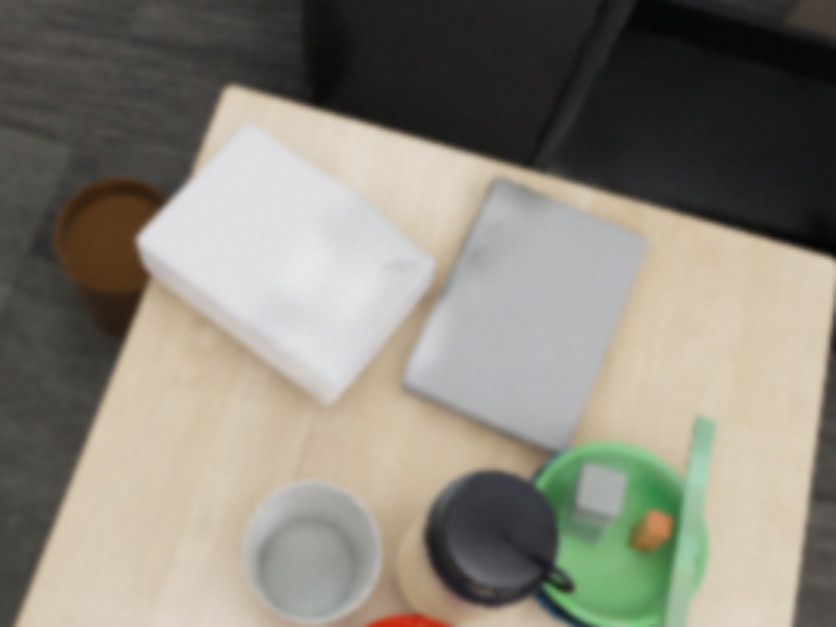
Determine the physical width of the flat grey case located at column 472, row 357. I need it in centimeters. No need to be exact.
15 cm
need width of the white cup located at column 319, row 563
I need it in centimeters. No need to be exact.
10 cm
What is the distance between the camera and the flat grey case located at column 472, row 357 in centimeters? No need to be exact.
93 cm
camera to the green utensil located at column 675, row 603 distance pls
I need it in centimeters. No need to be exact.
82 cm
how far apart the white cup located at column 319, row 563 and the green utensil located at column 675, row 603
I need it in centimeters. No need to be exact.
27 cm
